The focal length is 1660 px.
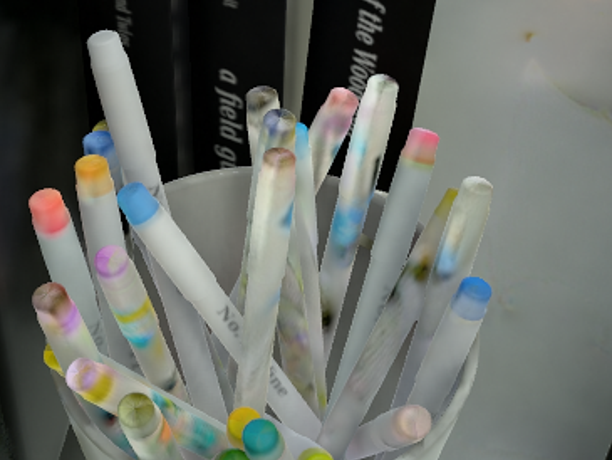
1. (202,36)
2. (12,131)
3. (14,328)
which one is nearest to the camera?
(12,131)

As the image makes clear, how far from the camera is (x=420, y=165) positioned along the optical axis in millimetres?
433

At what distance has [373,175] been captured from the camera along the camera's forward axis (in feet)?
1.436

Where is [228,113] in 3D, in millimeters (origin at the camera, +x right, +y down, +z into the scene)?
(-22, -33, 475)

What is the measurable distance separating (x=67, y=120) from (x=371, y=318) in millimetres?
98

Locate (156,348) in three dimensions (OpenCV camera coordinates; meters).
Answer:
(-0.037, 0.030, 0.416)

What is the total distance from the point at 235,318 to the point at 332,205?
44mm

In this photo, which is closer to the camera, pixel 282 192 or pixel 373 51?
pixel 282 192

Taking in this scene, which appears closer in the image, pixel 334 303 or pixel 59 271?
pixel 59 271

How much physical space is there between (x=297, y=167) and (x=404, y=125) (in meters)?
0.051

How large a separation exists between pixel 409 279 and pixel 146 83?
8.9 centimetres

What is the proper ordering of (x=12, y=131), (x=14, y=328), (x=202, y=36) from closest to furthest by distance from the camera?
(x=12, y=131) → (x=14, y=328) → (x=202, y=36)

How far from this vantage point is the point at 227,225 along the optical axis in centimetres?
46.5

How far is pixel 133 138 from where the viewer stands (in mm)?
412

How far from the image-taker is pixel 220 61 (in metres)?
0.461

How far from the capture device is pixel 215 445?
16.63 inches

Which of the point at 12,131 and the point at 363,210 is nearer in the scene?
the point at 12,131

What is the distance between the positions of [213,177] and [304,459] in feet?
0.325

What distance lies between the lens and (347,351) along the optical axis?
447mm

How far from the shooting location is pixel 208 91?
47.1 centimetres

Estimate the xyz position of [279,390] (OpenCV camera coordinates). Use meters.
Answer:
(-0.007, 0.044, 0.452)

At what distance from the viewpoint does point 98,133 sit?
0.417 m

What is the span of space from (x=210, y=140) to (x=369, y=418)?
0.095 meters
